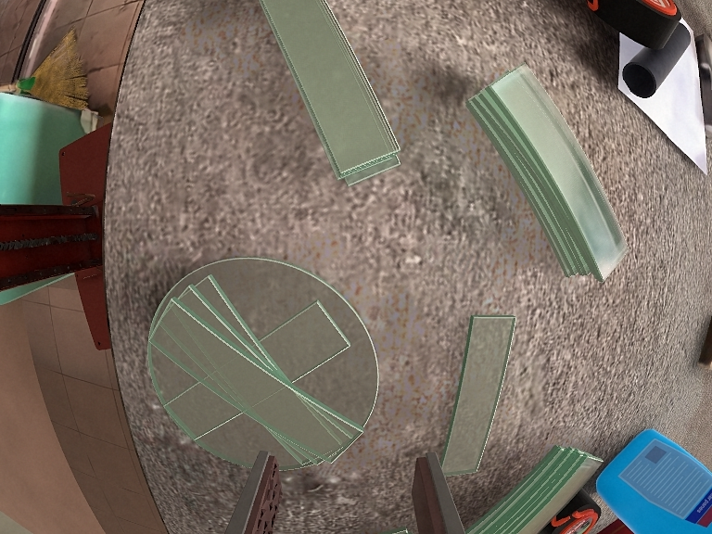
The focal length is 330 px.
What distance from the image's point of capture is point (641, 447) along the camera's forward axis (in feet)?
0.652

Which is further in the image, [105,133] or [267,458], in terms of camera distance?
[105,133]

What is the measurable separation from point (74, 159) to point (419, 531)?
98.7cm

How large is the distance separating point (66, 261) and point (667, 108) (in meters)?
0.952

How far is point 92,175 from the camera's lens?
1.996 ft

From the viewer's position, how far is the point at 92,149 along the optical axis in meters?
0.599

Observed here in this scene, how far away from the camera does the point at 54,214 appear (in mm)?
445

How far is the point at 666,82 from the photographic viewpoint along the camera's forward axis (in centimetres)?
16.6

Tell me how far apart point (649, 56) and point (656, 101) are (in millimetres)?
50

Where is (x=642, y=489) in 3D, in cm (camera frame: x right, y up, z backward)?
(26.1, -20.2, -16.2)

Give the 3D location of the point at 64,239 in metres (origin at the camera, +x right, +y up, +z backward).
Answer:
(-0.586, 0.055, -0.469)

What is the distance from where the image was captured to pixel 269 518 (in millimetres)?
74

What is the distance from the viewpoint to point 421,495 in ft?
0.261

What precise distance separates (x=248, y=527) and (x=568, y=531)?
309mm

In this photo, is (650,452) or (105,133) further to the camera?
(105,133)

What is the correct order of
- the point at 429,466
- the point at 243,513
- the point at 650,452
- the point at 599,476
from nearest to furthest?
the point at 243,513 < the point at 429,466 < the point at 650,452 < the point at 599,476

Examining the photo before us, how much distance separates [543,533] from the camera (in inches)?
7.56
